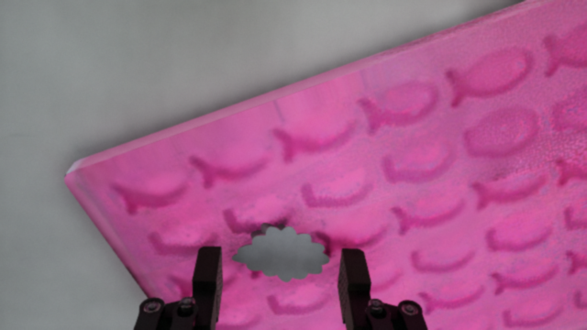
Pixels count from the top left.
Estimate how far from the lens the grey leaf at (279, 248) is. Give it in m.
0.180 m.
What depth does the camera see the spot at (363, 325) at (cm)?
14.6 cm.
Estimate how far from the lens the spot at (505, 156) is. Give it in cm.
17.1 cm.
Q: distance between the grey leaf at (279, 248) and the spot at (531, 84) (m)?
0.103 m.
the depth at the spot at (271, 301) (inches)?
7.9 in.
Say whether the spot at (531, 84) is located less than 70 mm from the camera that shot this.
No.
